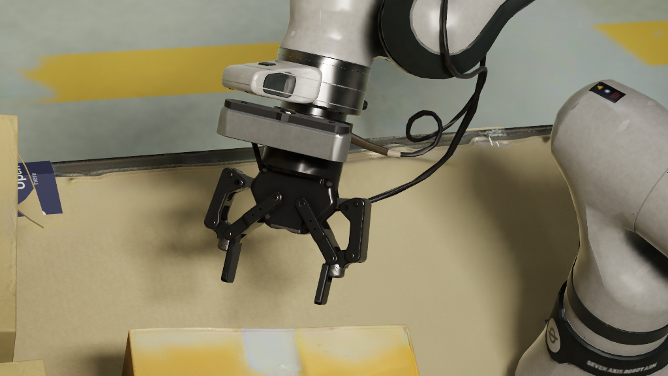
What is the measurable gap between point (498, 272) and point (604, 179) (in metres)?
0.427

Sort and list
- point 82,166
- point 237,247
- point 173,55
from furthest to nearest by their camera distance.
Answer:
point 173,55
point 82,166
point 237,247

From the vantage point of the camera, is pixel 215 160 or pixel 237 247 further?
pixel 215 160

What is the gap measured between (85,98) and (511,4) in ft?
6.148

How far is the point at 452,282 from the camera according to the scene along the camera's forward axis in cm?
260.2

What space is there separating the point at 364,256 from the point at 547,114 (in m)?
1.897

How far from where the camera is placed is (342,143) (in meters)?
2.133

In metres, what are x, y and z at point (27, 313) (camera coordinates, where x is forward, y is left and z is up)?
(2.477, 0.316, -0.129)

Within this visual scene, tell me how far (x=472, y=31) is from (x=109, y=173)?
2.074 ft

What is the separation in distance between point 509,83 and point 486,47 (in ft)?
6.519

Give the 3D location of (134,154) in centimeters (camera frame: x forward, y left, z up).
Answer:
(385.7, 32.0, 5.4)

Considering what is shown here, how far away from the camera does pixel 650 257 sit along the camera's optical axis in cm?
229.3

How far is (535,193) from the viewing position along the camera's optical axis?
8.874 ft

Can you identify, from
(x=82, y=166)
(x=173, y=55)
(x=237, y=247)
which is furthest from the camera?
(x=173, y=55)

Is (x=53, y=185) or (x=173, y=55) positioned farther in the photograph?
(x=173, y=55)

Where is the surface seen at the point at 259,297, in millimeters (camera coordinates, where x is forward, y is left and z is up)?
(2543, 78, -116)

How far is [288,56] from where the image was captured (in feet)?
7.223

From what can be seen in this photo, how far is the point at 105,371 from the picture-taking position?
2.448 meters

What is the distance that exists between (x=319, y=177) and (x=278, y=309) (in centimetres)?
36.5

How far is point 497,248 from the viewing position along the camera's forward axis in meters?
2.643

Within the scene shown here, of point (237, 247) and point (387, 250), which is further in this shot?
point (387, 250)

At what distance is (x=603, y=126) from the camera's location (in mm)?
2211

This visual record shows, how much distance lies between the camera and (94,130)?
3.874 metres
